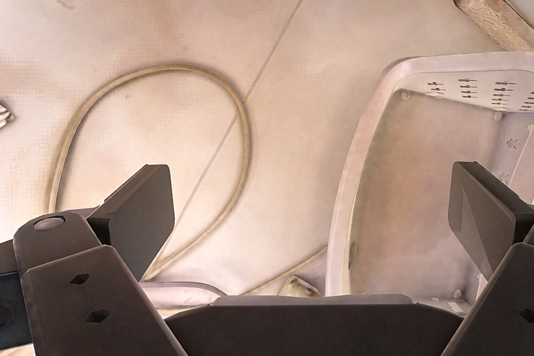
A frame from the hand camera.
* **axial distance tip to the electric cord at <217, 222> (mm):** 290
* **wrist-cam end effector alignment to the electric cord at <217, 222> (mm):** 111 to the left, then 170 down
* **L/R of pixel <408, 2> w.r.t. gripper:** right
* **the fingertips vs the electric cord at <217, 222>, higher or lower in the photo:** higher
